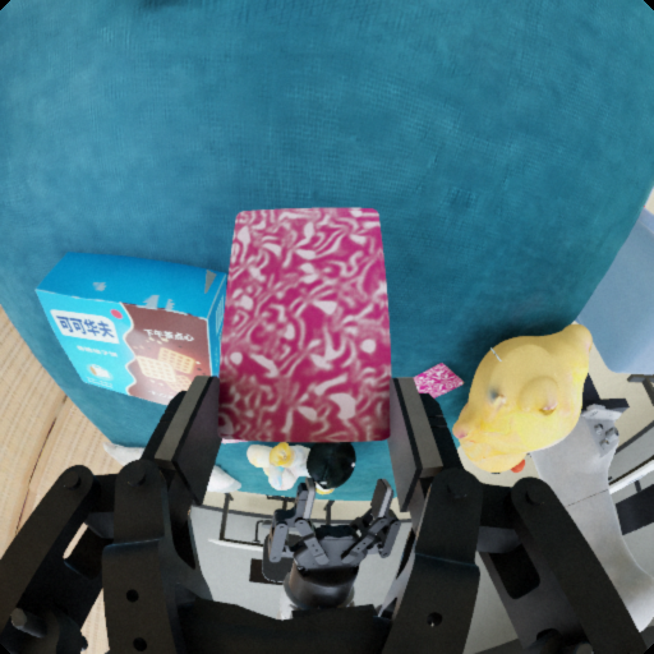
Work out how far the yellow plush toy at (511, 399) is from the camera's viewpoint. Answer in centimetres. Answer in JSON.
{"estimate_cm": 20.8}
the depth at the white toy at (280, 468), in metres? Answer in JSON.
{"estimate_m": 0.416}
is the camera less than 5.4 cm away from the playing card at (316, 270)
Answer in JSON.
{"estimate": false}
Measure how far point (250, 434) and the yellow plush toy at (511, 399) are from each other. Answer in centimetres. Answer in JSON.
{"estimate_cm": 20.3}
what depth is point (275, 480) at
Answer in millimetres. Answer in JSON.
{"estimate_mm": 416}
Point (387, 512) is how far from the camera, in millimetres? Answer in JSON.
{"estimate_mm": 283}
